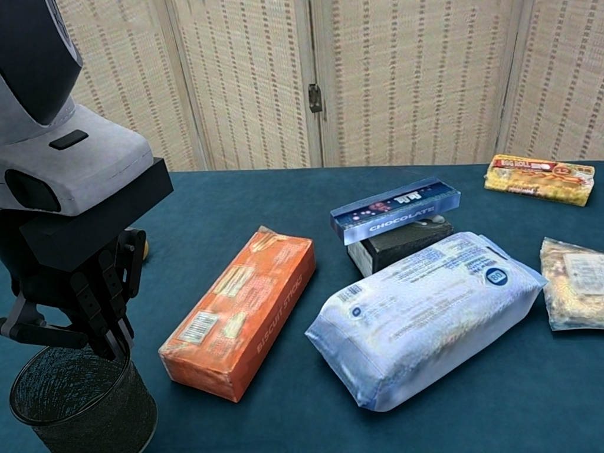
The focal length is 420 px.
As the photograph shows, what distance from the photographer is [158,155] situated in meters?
1.145

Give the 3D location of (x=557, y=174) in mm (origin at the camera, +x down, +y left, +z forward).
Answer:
(-82, -402, 668)

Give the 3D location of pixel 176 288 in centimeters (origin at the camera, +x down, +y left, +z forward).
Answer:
(8.7, 17.7, 59.8)

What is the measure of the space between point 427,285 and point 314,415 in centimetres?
17.4

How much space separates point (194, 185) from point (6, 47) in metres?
0.703

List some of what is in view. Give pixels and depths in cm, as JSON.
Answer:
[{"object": "yellow snack box", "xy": [562, 180], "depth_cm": 65.2}, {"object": "black pen holder", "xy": [131, 430], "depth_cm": 34.6}, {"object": "dark blue box", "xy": [349, 223], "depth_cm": 50.9}, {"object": "orange box", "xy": [236, 341], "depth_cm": 44.6}]

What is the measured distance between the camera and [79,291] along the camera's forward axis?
30.6 cm

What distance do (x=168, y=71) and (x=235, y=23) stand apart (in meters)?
0.276

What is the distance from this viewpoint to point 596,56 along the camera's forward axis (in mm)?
802

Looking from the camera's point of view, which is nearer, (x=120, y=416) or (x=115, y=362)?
(x=120, y=416)

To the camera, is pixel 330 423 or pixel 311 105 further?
pixel 311 105

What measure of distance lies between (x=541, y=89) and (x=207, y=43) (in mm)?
745

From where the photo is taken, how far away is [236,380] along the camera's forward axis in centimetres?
43.0

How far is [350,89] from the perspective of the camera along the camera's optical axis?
833mm

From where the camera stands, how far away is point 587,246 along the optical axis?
1.914 ft

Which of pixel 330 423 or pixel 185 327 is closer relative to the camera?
pixel 330 423

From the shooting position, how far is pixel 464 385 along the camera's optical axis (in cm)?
43.5

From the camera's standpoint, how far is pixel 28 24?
0.146 m
